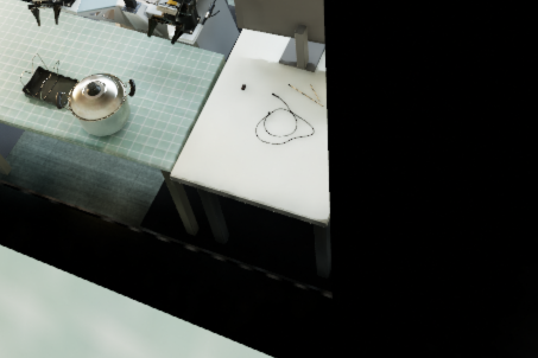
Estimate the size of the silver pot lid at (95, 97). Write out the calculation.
Real size: about 20.6 cm
Edges: (70, 97), (124, 97)
Size in the image = 124 - 70 = 54 px
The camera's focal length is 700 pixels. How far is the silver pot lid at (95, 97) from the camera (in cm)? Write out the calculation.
Distance from the camera = focal length * real size / size in the image = 700 * 20.6 / 54 = 267.0 cm
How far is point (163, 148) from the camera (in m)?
2.665
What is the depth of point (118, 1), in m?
3.244
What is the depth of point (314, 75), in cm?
277.9
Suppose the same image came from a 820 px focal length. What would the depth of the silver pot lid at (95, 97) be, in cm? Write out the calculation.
Distance from the camera = focal length * real size / size in the image = 820 * 20.6 / 54 = 312.8 cm
